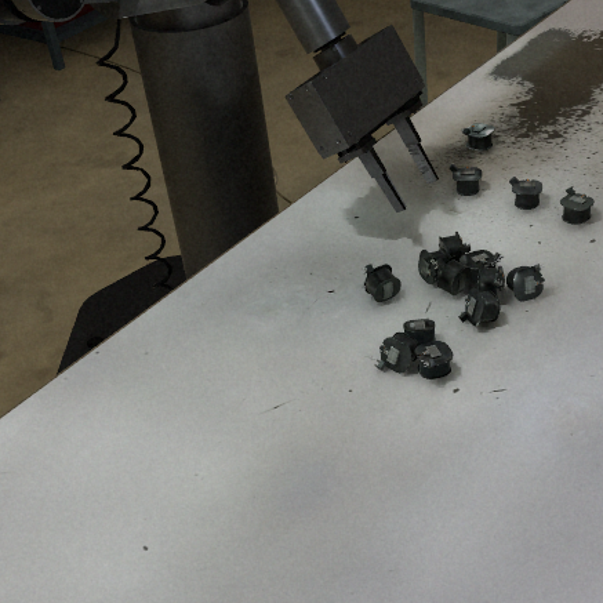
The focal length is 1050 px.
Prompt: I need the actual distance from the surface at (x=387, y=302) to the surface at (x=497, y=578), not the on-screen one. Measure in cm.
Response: ~37.2 cm

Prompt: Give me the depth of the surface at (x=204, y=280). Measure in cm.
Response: ~113.5 cm

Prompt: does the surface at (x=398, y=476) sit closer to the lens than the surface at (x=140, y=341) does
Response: yes

